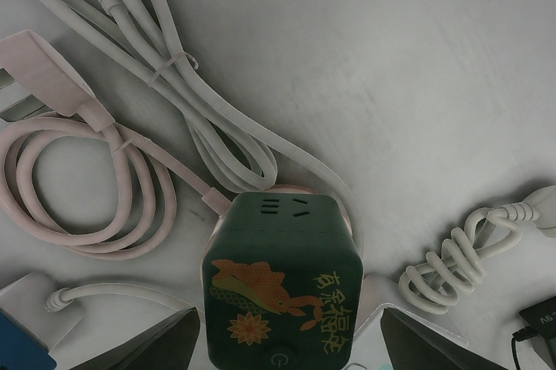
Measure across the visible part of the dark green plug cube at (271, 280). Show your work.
True size ≈ 5.5 cm
Edge pixels: (202, 280), (361, 280)
Size in the image = 361 - 202 = 159 px
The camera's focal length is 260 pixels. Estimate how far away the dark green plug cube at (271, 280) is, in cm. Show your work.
Depth = focal length × true size / size in the image = 260 × 5.5 / 159 = 9.0 cm
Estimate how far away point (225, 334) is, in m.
0.09
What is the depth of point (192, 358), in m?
0.22
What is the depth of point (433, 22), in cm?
14.2
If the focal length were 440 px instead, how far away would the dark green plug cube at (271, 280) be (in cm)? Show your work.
Depth = focal length × true size / size in the image = 440 × 5.5 / 159 = 15.2 cm
